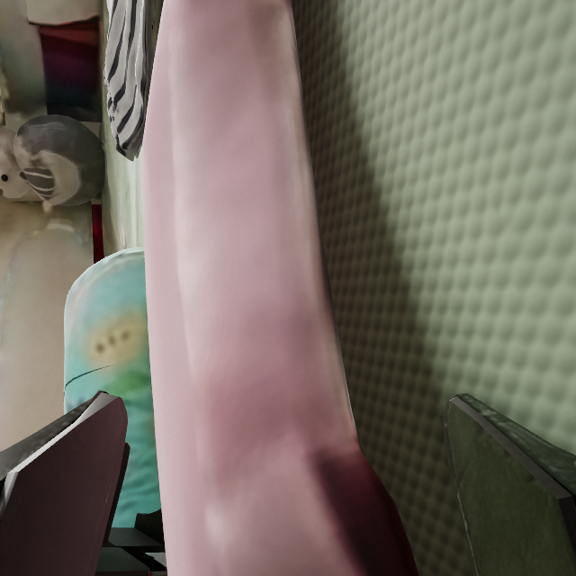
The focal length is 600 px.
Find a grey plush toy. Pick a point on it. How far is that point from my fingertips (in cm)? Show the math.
Where the fingertips would meet: at (281, 390), depth: about 14.1 cm
Grey plush toy: at (72, 162), depth: about 148.4 cm
Ahead = object depth - fingertip depth = 148.4 - 14.1 = 134.3 cm
Right of the fingertips: about -52.8 cm
Down from the fingertips: about -33.3 cm
Total distance = sqrt(ahead^2 + right^2 + down^2) = sqrt(134.3^2 + (-52.8)^2 + (-33.3)^2) = 148.1 cm
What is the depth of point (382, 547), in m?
0.134
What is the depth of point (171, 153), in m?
0.211
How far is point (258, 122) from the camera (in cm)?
18.8
